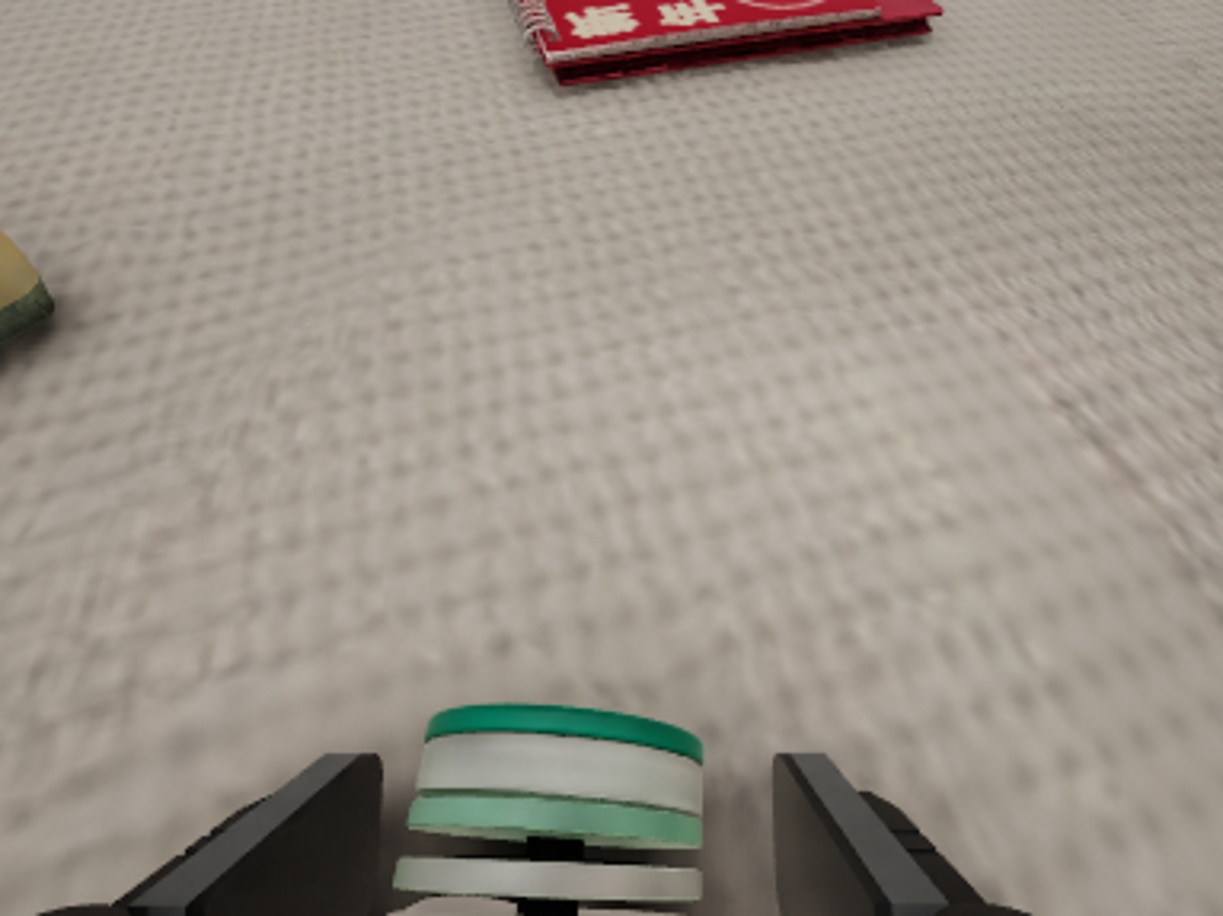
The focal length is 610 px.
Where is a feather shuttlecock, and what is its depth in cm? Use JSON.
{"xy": [573, 761], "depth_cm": 6.8}
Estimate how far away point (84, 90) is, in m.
0.24
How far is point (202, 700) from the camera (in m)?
0.11
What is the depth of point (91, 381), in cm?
15.3
